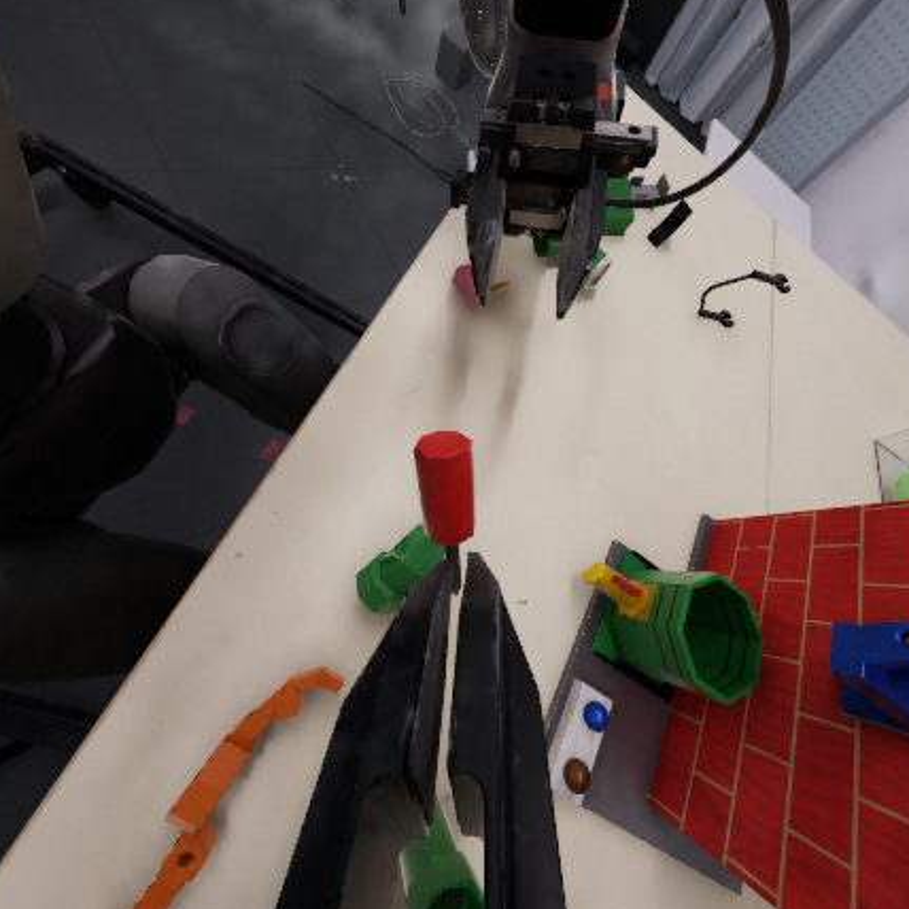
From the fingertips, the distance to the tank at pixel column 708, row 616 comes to 21.4 cm.
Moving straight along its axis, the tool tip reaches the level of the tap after 6.2 cm.
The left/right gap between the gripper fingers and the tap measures 9.8 cm to the right.
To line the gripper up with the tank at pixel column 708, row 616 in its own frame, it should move 15.6 cm to the right and 12.8 cm down.
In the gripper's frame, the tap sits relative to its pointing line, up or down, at 9.6 cm down.
